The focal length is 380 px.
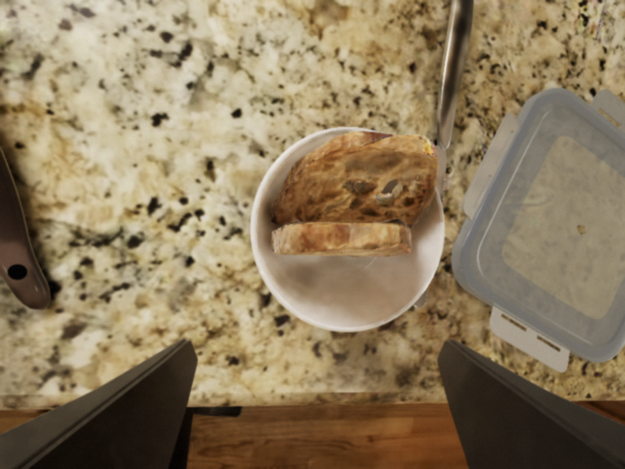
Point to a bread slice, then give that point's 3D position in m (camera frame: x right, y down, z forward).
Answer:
(314, 238), at (0.001, 0.002, 0.156)

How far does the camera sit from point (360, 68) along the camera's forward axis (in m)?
0.26

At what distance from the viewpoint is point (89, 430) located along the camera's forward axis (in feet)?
0.20

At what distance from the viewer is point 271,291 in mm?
189

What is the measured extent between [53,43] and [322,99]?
157mm

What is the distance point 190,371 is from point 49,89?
19.4 cm

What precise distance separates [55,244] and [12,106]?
79mm

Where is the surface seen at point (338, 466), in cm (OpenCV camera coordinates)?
(8.7, 76.4, 124.8)

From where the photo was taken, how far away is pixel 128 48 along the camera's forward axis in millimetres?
221

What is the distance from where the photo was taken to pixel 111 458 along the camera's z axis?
0.228 feet

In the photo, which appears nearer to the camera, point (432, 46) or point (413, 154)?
point (413, 154)

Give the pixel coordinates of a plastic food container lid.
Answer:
(583,183)

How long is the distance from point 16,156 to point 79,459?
0.21 meters

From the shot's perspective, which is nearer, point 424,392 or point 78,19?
point 78,19

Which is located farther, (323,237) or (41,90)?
(41,90)

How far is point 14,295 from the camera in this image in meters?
0.21

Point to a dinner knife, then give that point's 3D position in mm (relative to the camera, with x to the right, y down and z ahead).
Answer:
[460, 21], at (102, -147, 262)

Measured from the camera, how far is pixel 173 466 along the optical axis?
0.70 meters

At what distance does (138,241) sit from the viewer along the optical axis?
0.745 ft

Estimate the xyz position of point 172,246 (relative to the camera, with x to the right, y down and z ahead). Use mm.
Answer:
(-86, 7, 232)
